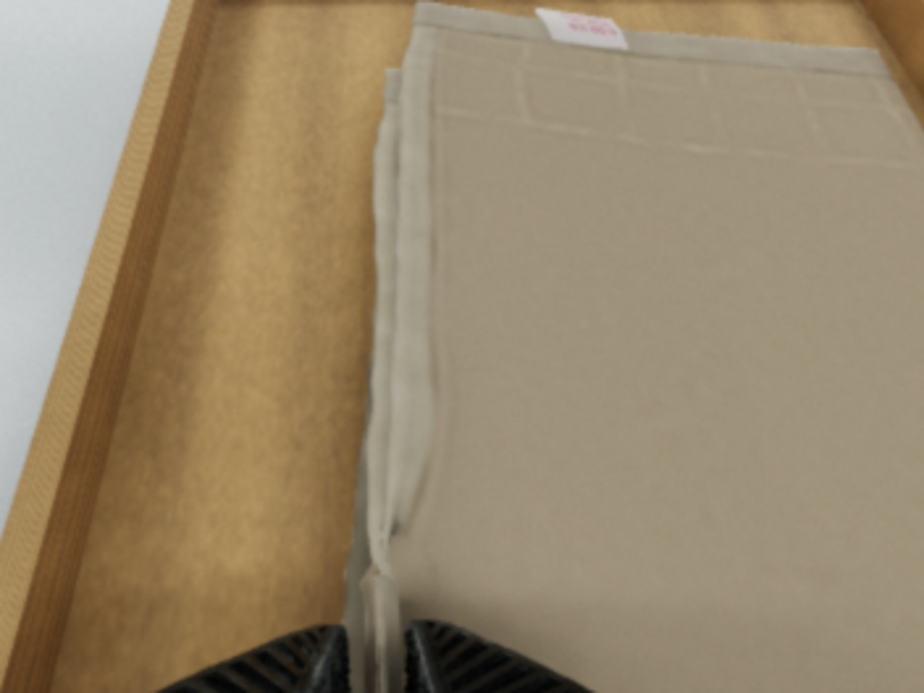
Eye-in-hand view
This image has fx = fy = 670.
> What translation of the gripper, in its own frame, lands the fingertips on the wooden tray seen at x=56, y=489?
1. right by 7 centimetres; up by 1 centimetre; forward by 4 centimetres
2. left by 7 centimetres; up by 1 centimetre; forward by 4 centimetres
2
